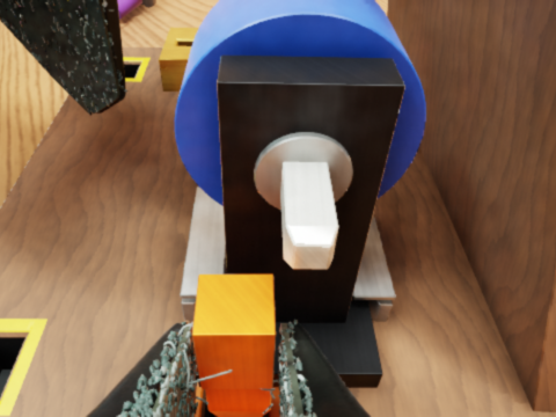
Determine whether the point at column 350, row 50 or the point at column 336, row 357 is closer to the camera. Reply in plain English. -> Pretty sure it's the point at column 350, row 50.
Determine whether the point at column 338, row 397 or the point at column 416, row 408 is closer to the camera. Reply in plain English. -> Pretty sure it's the point at column 338, row 397.
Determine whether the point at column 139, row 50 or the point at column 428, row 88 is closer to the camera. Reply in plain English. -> Pretty sure it's the point at column 428, row 88.
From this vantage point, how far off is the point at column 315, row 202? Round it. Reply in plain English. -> It's 7 cm away.
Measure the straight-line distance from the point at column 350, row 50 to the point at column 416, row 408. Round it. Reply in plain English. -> Somewhere around 8 cm.
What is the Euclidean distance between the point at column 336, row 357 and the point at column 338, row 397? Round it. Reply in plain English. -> About 5 cm.
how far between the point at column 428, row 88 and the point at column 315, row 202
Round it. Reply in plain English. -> About 11 cm apart.
